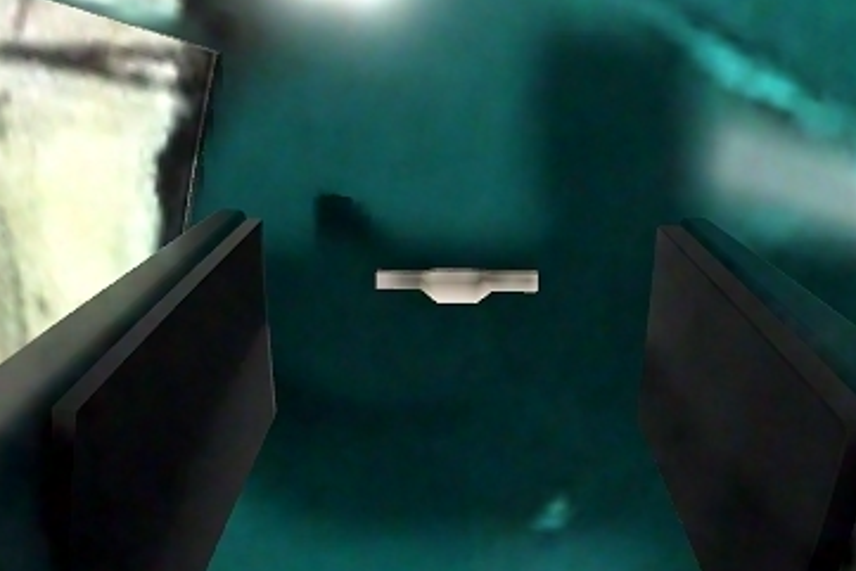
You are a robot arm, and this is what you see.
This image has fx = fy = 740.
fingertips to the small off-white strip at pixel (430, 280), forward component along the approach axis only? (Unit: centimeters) 3.4
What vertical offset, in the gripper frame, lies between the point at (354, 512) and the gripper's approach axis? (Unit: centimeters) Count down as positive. +6.0
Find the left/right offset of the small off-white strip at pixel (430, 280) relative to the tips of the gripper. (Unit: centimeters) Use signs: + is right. -0.5
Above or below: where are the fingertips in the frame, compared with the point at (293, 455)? above
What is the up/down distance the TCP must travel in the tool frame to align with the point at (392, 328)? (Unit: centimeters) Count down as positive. +1.6
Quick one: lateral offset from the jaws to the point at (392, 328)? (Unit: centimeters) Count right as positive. -1.3
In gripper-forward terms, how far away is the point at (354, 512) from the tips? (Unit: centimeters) 3.7
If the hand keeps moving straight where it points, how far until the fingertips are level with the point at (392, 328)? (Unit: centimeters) 3.7
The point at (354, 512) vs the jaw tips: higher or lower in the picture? lower
